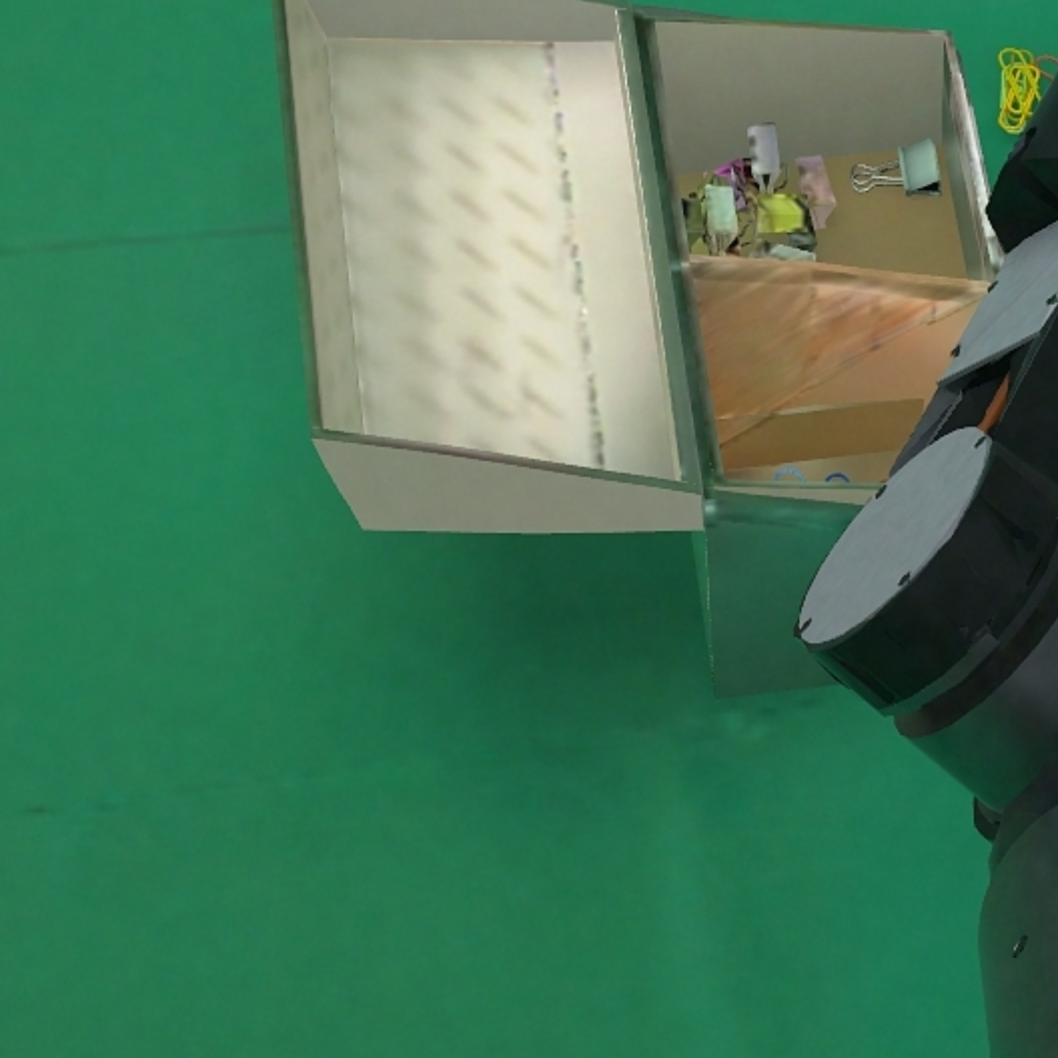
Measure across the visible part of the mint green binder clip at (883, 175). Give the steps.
True size ≈ 2.7 cm
Edge pixels: (851, 182), (937, 166)
Size in pixels = √((937 − 851)² + (182 − 166)²) = 87 px
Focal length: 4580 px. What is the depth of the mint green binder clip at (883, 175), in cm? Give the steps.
Distance = focal length × true size ÷ size in pixels = 4580 × 2.7 ÷ 87 = 142.1 cm
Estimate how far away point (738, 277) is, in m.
1.303
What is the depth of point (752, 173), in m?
1.395
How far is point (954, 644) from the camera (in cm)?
89.2
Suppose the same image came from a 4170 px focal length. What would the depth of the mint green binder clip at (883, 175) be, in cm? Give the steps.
Distance = focal length × true size ÷ size in pixels = 4170 × 2.7 ÷ 87 = 129.4 cm
